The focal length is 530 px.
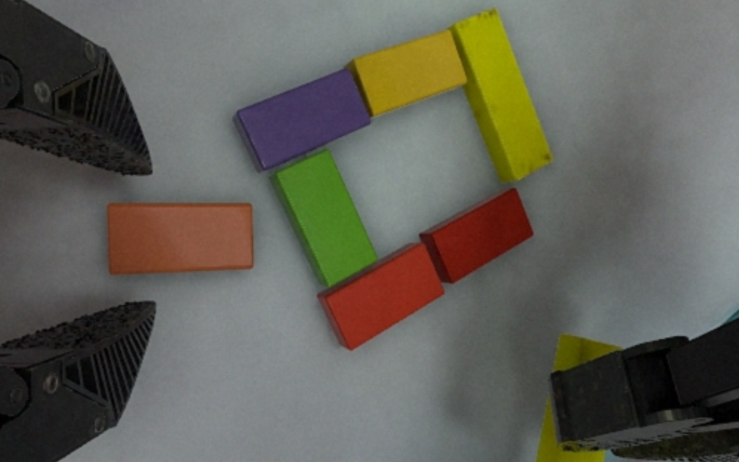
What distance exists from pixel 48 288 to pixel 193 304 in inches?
2.36

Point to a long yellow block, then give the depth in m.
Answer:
(502, 116), 0.295 m

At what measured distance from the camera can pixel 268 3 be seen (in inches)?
10.14

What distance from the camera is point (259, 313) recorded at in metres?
0.252

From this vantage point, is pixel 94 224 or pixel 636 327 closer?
pixel 94 224

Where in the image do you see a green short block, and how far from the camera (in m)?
(310, 213), 0.248 m

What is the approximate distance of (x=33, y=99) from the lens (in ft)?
0.384

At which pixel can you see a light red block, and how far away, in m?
(368, 289), 0.259 m

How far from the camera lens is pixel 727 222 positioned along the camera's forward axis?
15.49 inches

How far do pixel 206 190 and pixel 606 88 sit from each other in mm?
261

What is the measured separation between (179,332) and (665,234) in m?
0.318

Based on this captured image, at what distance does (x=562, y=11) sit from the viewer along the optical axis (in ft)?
1.094

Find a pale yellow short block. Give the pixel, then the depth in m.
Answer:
(430, 55), 0.277 m

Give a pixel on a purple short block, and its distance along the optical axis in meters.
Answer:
(322, 104), 0.252 meters

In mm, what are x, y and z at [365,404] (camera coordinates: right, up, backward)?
(-3, -91, -274)

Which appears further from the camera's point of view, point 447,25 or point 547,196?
point 547,196

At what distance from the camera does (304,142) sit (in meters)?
0.248

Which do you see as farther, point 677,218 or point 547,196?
point 677,218

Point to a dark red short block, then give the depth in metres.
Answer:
[485,228], 0.288 metres

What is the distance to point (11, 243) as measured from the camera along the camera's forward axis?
8.28 inches

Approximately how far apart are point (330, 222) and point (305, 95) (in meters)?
0.061

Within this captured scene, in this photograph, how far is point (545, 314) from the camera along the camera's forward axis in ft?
1.063

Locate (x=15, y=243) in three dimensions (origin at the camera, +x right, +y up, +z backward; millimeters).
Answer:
(-147, -5, -211)
